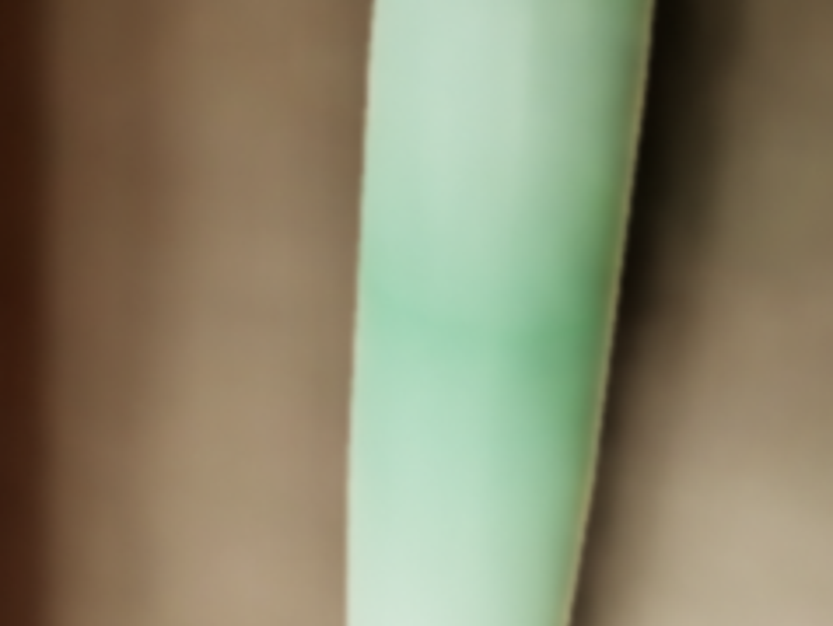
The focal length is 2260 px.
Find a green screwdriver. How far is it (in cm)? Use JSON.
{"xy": [467, 29], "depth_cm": 12.2}
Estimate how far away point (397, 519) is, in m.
0.142
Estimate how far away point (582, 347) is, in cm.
13.6
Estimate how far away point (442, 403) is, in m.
0.135
